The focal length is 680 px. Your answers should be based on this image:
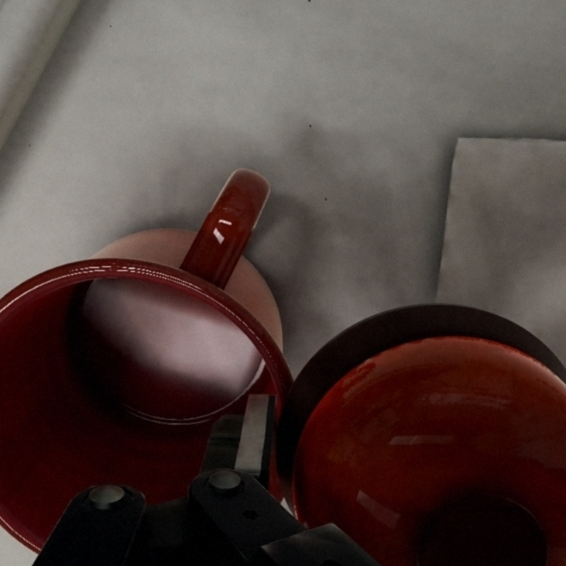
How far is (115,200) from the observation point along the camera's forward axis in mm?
241

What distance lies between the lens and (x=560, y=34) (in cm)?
22.6

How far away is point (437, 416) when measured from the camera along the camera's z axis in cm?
12.2

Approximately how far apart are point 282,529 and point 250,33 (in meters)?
0.17

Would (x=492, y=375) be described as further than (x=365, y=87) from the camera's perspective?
No

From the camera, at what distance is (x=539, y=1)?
223 millimetres

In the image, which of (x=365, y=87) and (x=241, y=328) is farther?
(x=365, y=87)

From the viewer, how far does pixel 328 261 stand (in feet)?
0.81

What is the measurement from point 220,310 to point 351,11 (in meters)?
0.12

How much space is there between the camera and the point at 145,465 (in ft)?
0.77

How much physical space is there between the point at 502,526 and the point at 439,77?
15.9 centimetres

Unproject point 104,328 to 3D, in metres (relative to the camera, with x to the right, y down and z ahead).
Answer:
(-0.066, 0.017, 0.251)

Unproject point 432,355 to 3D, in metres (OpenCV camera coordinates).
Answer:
(0.029, 0.014, 0.130)

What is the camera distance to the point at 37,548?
184mm

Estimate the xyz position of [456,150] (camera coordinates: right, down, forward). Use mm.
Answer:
(59, -45, 230)

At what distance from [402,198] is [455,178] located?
1.9 centimetres

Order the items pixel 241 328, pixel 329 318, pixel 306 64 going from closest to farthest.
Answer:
pixel 241 328 < pixel 306 64 < pixel 329 318

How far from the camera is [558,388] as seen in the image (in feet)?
0.42

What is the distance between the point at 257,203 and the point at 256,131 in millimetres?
57

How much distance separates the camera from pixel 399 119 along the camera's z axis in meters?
0.23

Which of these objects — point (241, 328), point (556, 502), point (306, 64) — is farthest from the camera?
point (306, 64)
